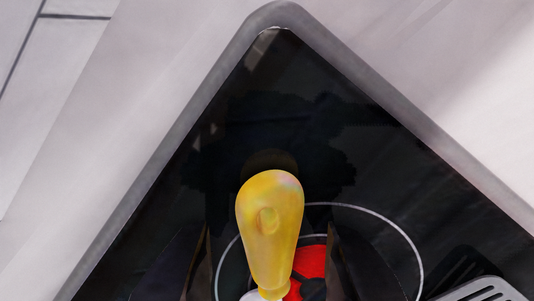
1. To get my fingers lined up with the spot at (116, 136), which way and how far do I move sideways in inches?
left 2.2
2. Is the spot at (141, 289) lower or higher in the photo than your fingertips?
lower
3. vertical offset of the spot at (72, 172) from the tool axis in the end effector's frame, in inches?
up 1.0
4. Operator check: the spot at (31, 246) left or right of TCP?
left
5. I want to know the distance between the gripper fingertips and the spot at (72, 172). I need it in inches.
3.3
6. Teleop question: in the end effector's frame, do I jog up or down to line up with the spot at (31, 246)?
down
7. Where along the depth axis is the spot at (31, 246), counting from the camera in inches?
5.5
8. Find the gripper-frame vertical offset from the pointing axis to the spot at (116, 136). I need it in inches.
up 1.6
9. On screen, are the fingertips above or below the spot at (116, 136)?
below
